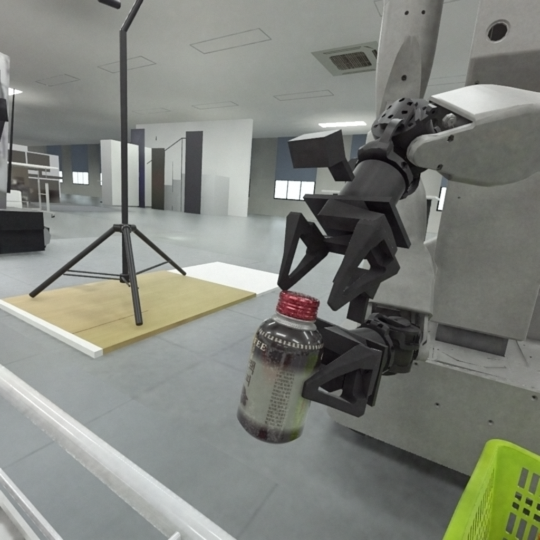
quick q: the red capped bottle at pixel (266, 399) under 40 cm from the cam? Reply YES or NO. YES
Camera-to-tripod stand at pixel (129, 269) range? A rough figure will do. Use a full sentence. Looking through the camera, the tripod stand at pixel (129, 269) is about 126 cm away.
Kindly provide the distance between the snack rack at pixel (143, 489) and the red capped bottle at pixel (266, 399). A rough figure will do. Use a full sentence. Measured in 3D, the distance from the snack rack at pixel (143, 489) to the red capped bottle at pixel (266, 399) is 15 cm.
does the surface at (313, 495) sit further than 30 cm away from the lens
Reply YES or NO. YES
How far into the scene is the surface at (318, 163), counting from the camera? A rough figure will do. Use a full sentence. The camera depth at the surface at (318, 163) is 27 cm.
